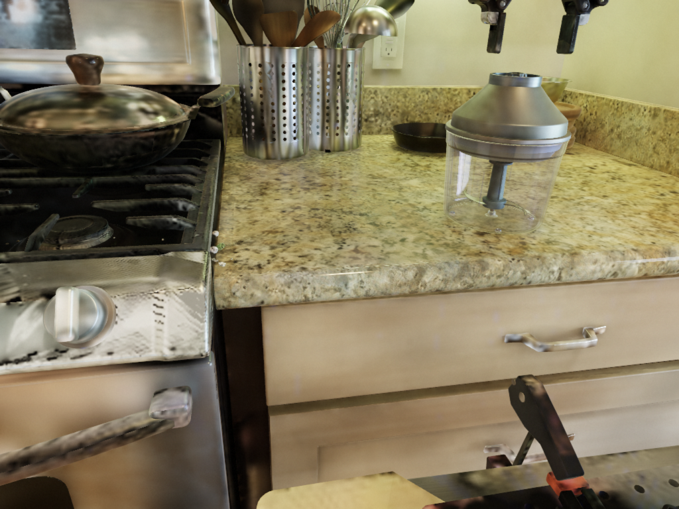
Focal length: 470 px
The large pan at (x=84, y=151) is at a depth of 23 inches.
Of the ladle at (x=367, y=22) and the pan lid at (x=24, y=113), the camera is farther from the ladle.
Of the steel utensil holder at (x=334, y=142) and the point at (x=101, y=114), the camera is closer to the point at (x=101, y=114).
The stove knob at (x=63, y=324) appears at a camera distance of 13 inches.
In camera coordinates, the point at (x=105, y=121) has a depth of 23 inches.
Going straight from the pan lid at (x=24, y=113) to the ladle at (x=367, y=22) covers 19 inches.
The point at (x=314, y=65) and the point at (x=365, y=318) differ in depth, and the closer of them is the point at (x=365, y=318).
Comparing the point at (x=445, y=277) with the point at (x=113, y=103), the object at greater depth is the point at (x=113, y=103).
